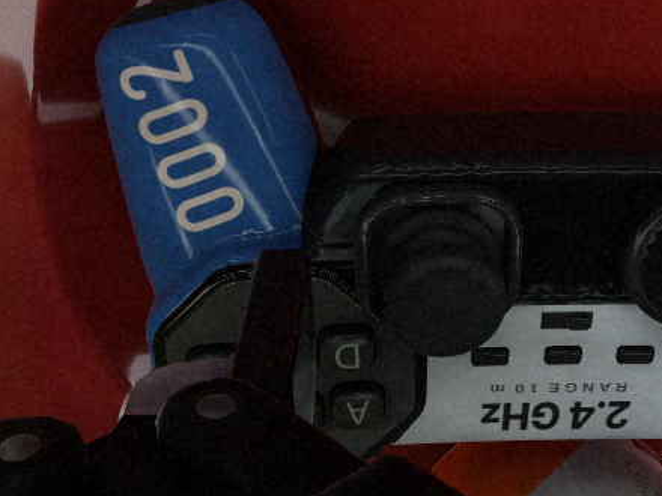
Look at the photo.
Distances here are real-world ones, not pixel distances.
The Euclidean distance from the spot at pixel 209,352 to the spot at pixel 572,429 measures seven centimetres.
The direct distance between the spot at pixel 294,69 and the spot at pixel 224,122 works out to two centimetres.
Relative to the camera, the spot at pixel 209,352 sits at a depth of eighteen centimetres.
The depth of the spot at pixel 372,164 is seventeen centimetres.
